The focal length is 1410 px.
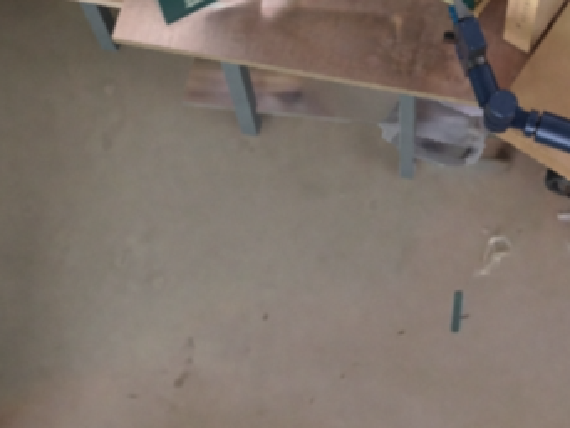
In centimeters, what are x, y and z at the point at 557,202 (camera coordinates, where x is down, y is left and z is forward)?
(-3.2, -77.7, 398.4)

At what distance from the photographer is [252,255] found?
400.8 centimetres

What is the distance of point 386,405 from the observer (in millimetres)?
3857

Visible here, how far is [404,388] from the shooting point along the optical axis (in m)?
3.865

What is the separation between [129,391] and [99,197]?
569mm

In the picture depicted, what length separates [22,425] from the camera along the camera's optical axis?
3932 millimetres

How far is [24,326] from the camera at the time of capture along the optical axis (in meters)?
4.008

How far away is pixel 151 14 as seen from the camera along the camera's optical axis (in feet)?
11.297

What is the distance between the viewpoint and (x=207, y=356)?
393.8cm

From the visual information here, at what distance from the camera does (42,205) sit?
13.461ft

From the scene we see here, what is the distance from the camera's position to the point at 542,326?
388.1 cm

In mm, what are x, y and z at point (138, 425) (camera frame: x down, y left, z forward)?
(570, 395, 3902)

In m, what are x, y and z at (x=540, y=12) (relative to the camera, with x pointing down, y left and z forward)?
(-0.459, -0.583, 3.168)
